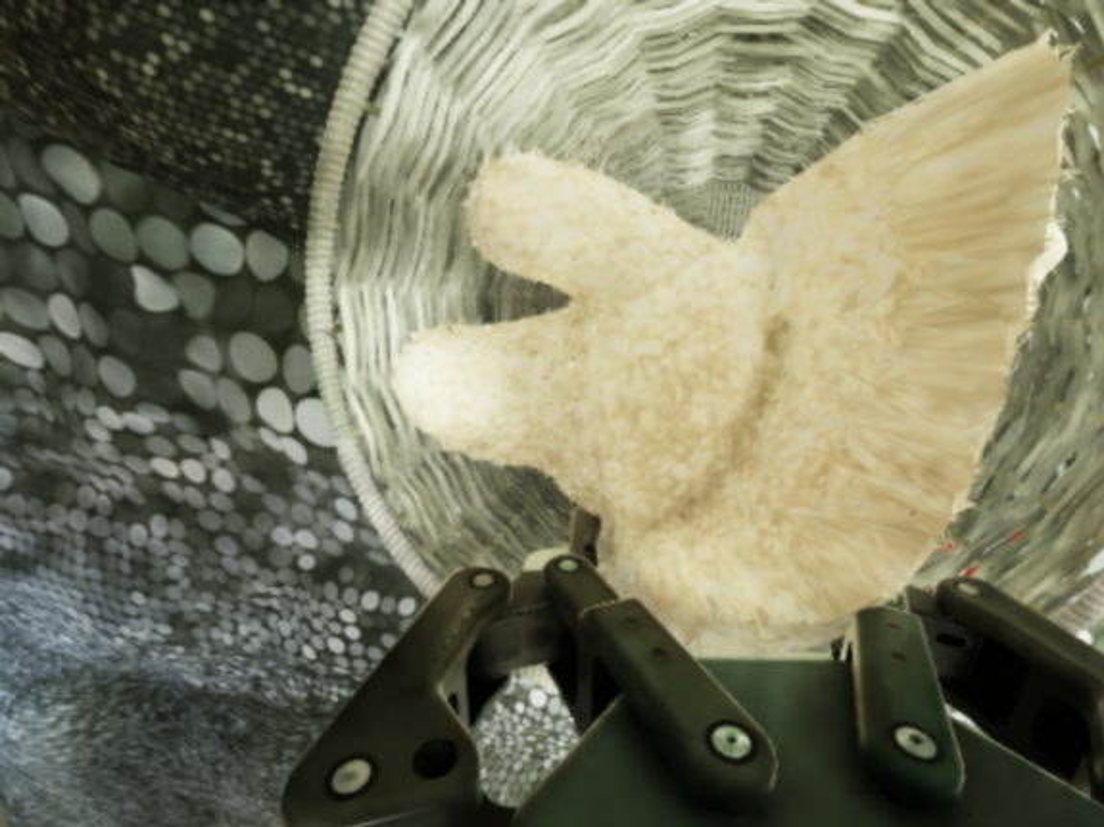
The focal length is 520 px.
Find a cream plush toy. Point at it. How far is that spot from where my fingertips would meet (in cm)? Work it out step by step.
Where the fingertips would meet: pixel (683, 527), depth ≈ 17.0 cm
Cream plush toy: pixel (830, 446), depth ≈ 12.3 cm
Ahead = object depth - fingertip depth = 12.3 - 17.0 = -4.7 cm
Right of the fingertips ≈ 2.9 cm
Down from the fingertips ≈ -2.5 cm
Total distance = √(ahead² + right² + down²) = √((-4.7)² + 2.9² + (-2.5)²) = 6.1 cm
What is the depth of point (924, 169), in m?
0.096
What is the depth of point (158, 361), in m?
0.466
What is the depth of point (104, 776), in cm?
80.7
